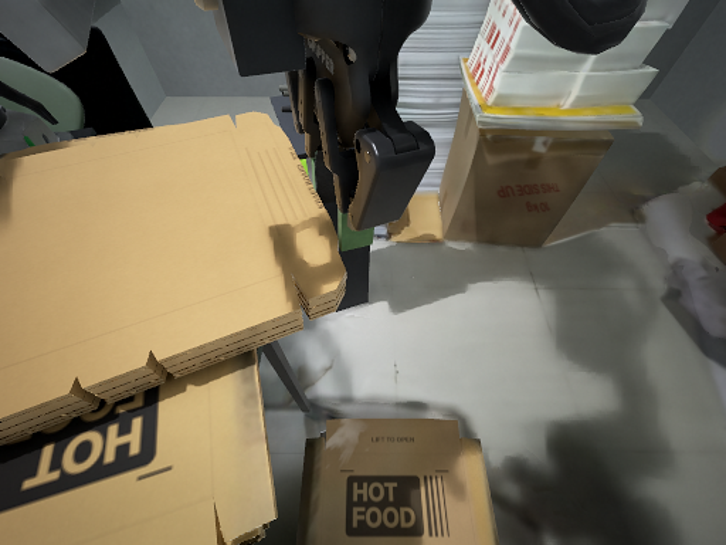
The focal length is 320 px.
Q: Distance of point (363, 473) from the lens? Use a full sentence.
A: The depth of point (363, 473) is 393 mm.
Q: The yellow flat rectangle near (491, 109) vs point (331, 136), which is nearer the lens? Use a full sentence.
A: Out of the yellow flat rectangle near (491, 109) and point (331, 136), closest to the camera is point (331, 136).
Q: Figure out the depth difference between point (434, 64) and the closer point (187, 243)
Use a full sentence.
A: Relative to the camera, point (434, 64) is deeper than point (187, 243) by 1028 mm.
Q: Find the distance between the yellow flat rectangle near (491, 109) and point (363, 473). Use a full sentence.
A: distance from the yellow flat rectangle near (491, 109) to point (363, 473) is roughly 1039 mm
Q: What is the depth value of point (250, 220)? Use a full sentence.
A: In this image, the depth of point (250, 220) is roughly 223 mm.
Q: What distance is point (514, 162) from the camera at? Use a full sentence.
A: Relative to the camera, point (514, 162) sits at a depth of 1143 mm.
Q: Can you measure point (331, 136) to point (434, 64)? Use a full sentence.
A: Point (434, 64) lies at a distance from point (331, 136) of about 1336 mm.
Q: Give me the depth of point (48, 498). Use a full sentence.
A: From the viewpoint of this photo, point (48, 498) is 153 mm away.
